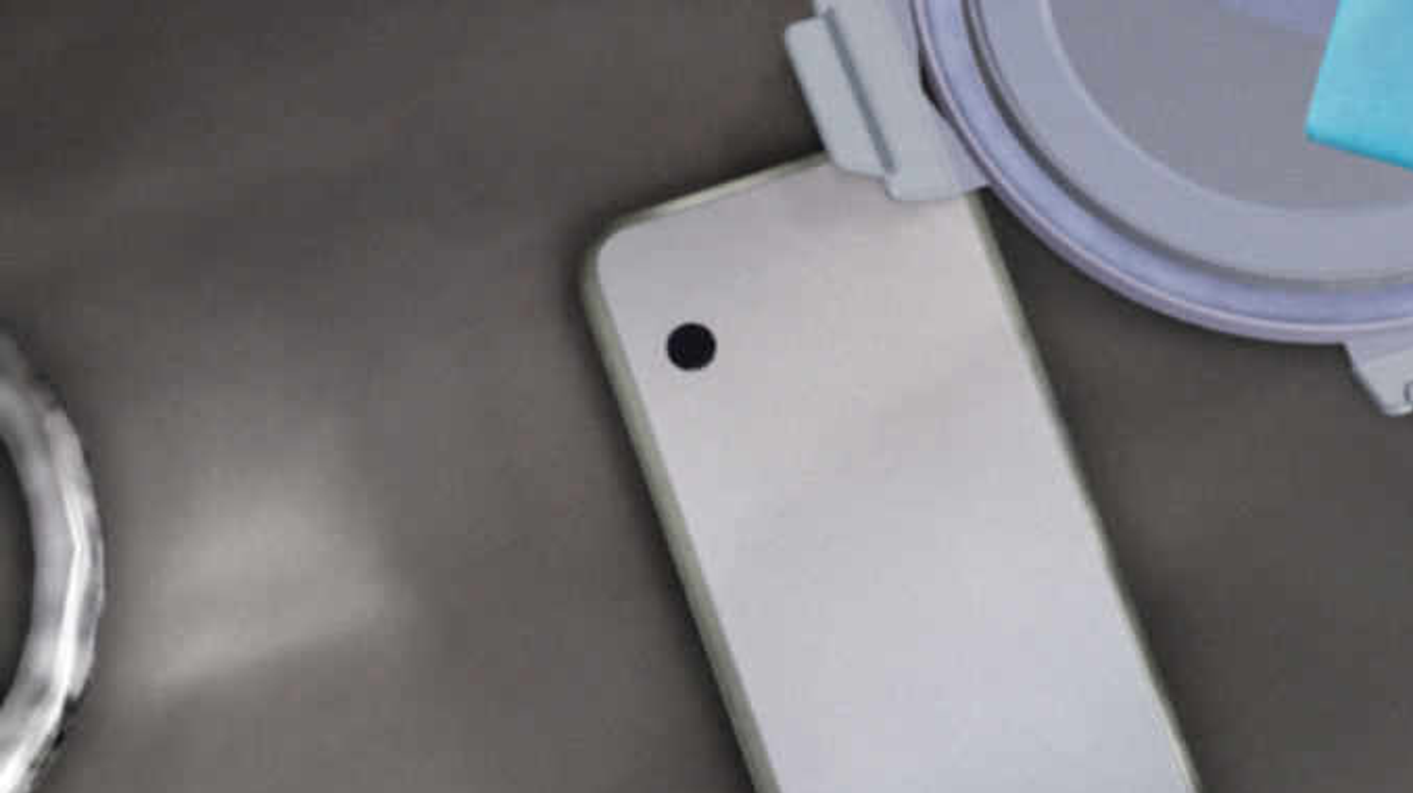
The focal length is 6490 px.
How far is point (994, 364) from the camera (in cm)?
116.5
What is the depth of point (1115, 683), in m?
1.146
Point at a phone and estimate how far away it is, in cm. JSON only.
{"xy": [963, 708], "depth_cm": 114.5}
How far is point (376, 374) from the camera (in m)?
1.177
